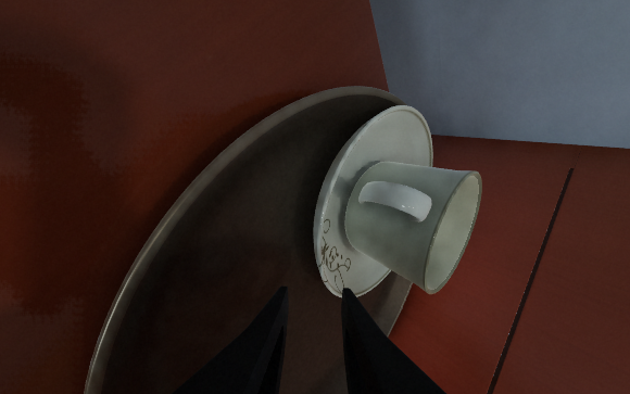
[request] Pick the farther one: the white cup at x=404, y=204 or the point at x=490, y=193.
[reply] the point at x=490, y=193
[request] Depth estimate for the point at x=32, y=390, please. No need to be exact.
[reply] 7 cm
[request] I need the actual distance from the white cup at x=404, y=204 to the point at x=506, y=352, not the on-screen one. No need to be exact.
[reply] 24 cm
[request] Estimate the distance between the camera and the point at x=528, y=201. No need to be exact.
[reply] 29 cm
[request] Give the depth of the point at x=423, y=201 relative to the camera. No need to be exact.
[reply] 10 cm
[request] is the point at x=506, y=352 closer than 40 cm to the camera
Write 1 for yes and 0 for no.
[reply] 1
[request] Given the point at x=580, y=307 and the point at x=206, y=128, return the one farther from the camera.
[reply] the point at x=580, y=307
